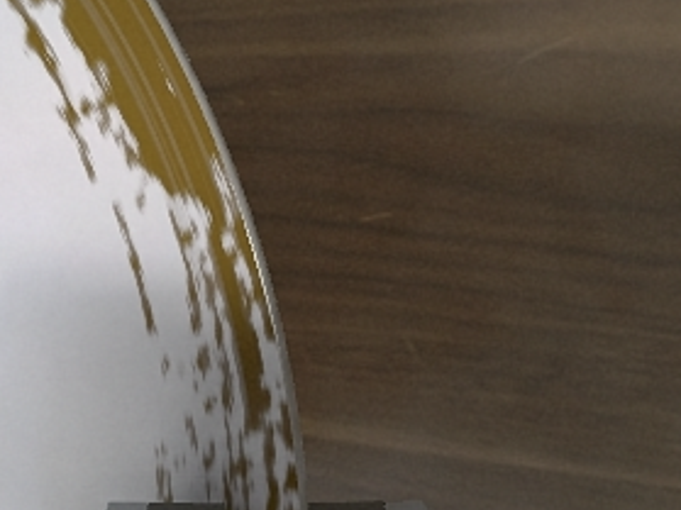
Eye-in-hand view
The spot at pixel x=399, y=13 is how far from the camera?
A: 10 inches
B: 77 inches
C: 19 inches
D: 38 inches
A
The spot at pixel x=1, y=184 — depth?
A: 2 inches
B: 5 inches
B
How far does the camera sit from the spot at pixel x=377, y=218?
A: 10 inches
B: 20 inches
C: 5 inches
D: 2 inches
A
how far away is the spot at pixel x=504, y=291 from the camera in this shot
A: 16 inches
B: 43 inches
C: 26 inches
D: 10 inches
D
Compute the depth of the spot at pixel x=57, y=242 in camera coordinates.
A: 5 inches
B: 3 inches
A
